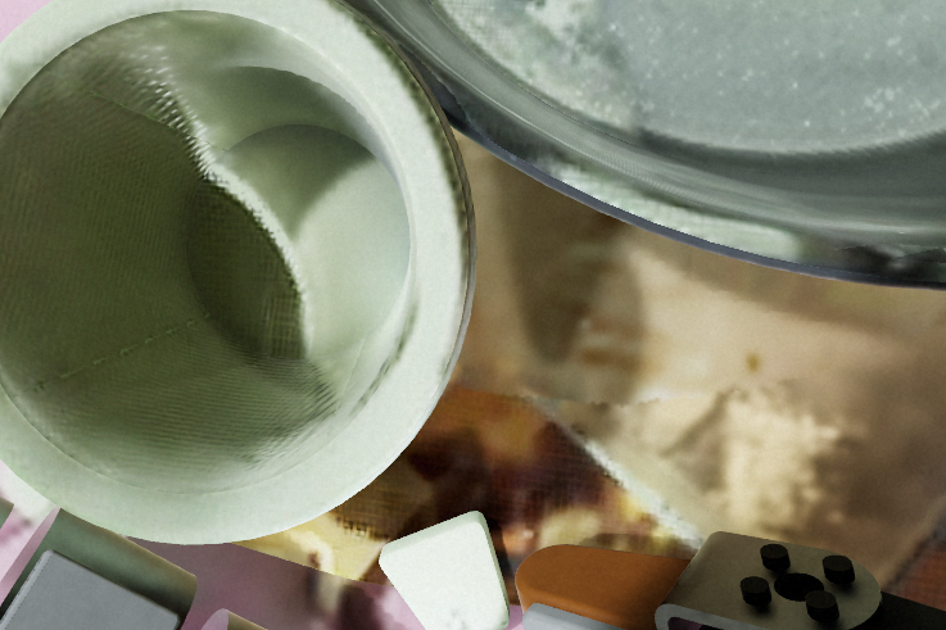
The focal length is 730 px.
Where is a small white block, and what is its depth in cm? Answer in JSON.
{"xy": [451, 603], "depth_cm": 15.6}
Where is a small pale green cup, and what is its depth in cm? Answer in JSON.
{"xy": [127, 163], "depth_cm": 12.7}
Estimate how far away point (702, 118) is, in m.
0.154
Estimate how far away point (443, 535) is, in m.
0.156
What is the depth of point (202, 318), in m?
0.149
